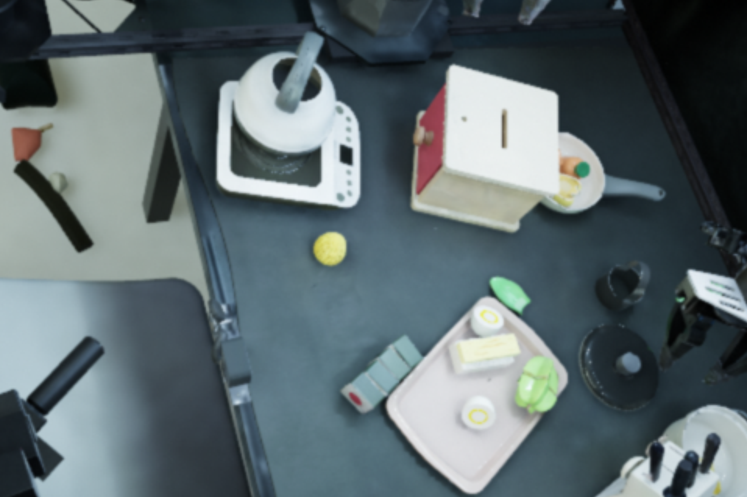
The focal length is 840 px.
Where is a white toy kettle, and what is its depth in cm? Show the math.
Location: (265, 106)
Edges: (274, 53), (295, 155)
Span in the image = sqrt((295 - 274)^2 + (155 - 53)^2) = 104 px
Actual span ≈ 12.1 cm
Distance = focal length * actual span / span in the image = 840 * 12.1 / 104 = 97.7 cm
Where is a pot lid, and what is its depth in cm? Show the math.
Location: (630, 363)
Edges: (586, 335), (651, 400)
Span in the image = sqrt((651 - 586)^2 + (400 - 335)^2) = 92 px
Actual span ≈ 11.5 cm
Distance = focal length * actual span / span in the image = 840 * 11.5 / 92 = 105.0 cm
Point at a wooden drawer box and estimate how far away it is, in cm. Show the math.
Location: (474, 155)
Edges: (472, 222), (505, 78)
Span in the image = sqrt((505 - 472)^2 + (222 - 78)^2) = 148 px
Actual span ≈ 18.4 cm
Distance = focal length * actual span / span in the image = 840 * 18.4 / 148 = 104.4 cm
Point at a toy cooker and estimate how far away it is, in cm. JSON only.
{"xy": [290, 181], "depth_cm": 100.5}
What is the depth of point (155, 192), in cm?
166.7
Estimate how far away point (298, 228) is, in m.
1.026
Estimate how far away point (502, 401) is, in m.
1.018
